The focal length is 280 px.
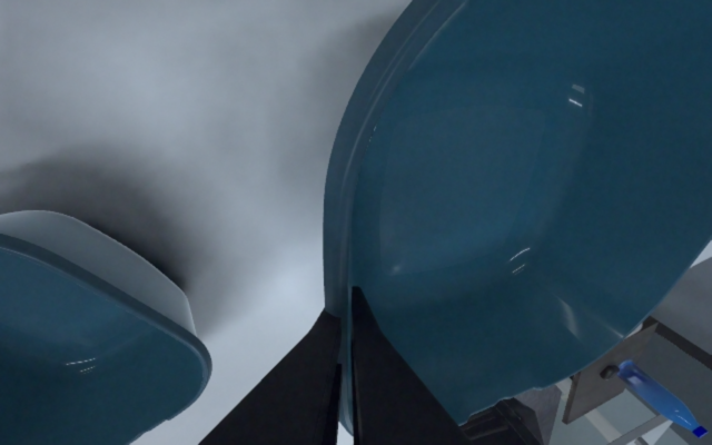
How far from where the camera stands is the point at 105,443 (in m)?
0.172

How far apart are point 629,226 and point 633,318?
61 mm

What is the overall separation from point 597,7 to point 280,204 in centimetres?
17.4

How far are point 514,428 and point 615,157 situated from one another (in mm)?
1010

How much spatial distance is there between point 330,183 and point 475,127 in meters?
0.128

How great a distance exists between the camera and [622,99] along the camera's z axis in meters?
0.155

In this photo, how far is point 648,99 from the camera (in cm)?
14.8

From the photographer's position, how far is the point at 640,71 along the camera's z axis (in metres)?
0.140

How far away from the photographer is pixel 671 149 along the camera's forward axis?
0.494 feet

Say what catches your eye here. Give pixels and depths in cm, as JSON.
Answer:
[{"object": "water bottle", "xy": [642, 378], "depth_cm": 92.4}]

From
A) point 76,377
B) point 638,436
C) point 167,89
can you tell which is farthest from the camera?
point 638,436

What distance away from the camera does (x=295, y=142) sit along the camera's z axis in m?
0.175

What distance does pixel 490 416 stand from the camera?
0.887m

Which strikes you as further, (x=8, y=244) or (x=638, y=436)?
(x=638, y=436)

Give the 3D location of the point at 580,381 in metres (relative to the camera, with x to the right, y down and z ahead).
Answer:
(0.740, 0.523, 0.925)

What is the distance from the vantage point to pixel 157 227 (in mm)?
175

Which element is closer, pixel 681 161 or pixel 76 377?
pixel 681 161

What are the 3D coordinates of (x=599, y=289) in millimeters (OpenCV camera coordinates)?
(168, 47, 194)
